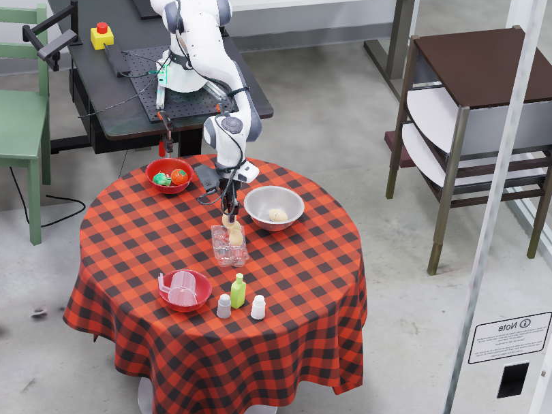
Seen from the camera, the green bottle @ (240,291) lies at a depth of 13.5 feet.
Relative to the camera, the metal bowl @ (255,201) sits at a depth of 14.8 feet.
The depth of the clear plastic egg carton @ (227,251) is 14.2 feet.
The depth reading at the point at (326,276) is 14.2 feet.
